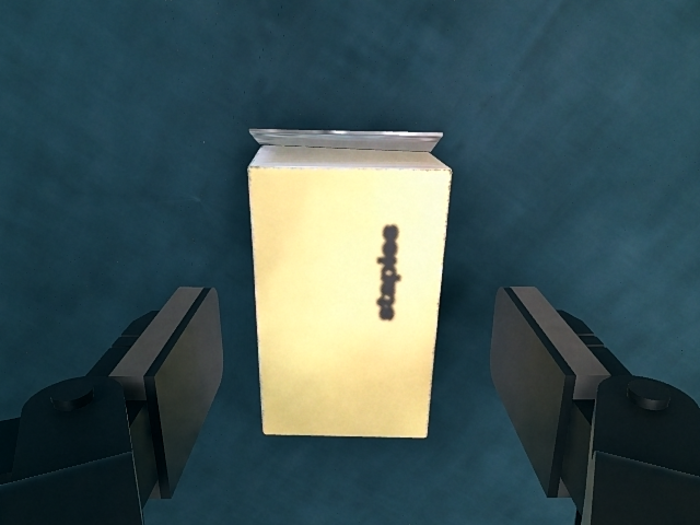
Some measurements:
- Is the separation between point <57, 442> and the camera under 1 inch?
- No.
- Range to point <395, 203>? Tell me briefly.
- It's 4.0 inches away.
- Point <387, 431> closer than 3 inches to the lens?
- No.
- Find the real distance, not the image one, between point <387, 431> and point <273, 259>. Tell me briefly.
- ~1.7 inches
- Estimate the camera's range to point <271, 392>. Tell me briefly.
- Roughly 4.5 inches from the viewpoint.
